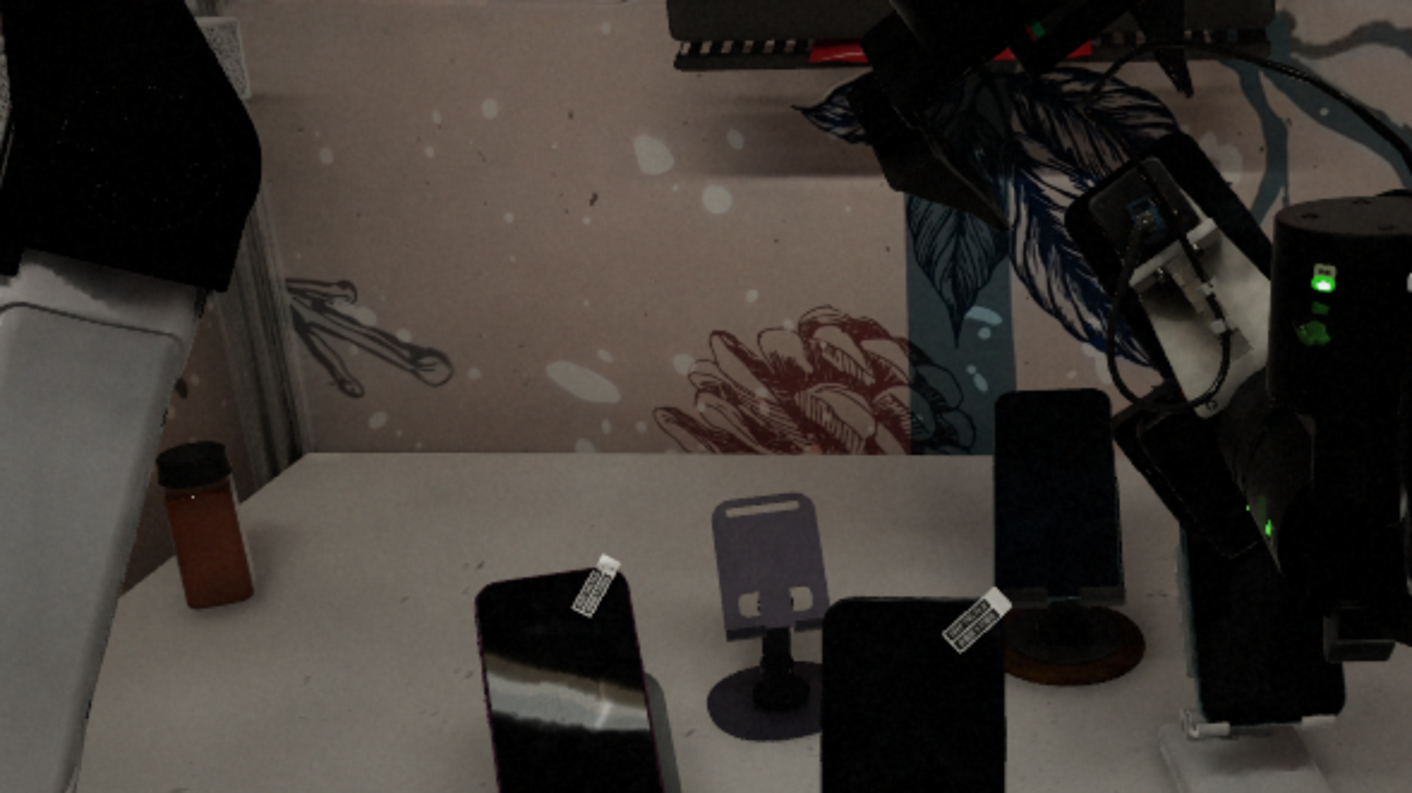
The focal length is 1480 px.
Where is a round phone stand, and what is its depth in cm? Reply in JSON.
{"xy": [1099, 645], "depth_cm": 86.5}
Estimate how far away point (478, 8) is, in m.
1.15
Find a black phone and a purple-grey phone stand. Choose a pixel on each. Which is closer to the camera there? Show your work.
Black phone: pixel (931, 748), depth ≈ 57.0 cm
Purple-grey phone stand: pixel (749, 549), depth ≈ 81.6 cm
Comparison: 57.0 < 81.6
Closer to the camera: black phone
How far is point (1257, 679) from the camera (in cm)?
71.2
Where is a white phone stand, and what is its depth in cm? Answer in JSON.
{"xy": [1223, 777], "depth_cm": 73.8}
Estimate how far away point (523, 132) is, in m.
1.18
